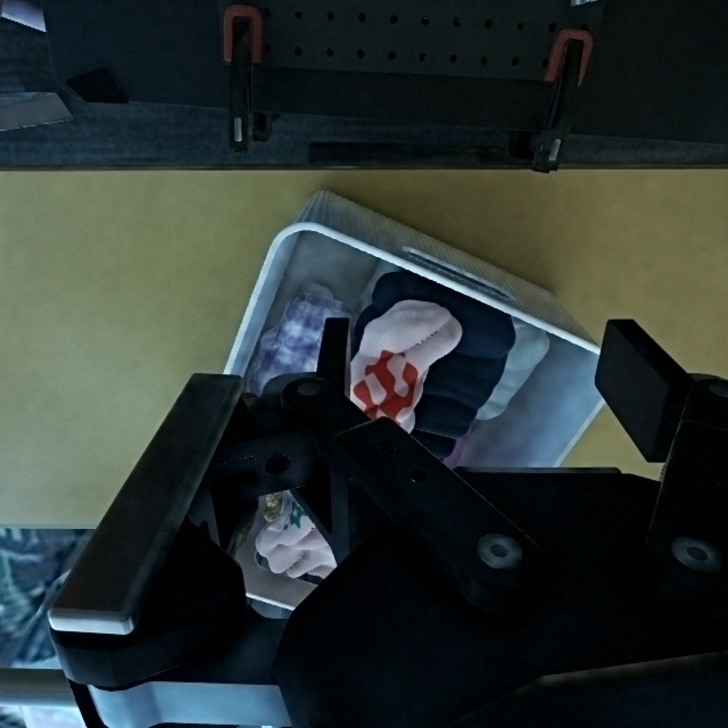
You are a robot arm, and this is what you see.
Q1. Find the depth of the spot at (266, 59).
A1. Depth: 46.6 centimeters.

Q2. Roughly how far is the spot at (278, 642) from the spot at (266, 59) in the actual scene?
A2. Roughly 48.8 centimeters.

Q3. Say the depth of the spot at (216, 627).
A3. 7.3 centimeters from the camera.

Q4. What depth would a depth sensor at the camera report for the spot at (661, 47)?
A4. About 46.9 centimeters.

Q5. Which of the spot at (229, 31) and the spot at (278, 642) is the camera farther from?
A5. That would be the spot at (229, 31).

